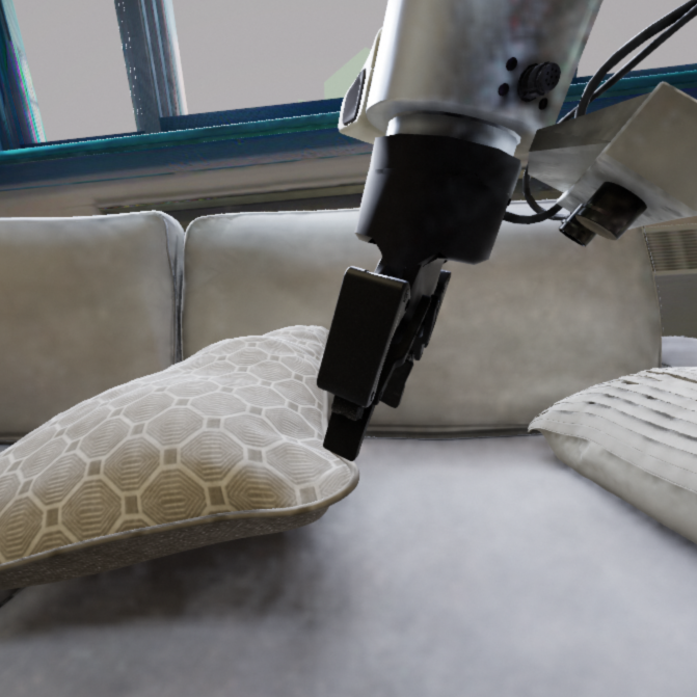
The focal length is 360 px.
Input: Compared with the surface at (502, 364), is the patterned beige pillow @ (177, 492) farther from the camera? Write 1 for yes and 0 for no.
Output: 0
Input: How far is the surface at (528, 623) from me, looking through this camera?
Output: about 25.8 centimeters
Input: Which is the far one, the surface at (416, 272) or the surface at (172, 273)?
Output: the surface at (172, 273)
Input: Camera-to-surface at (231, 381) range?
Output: about 35.9 centimeters
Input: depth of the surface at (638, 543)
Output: about 35.5 centimeters
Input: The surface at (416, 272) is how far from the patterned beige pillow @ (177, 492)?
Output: about 20.5 centimeters
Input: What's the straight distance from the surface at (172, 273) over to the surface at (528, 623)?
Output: about 81.7 centimeters
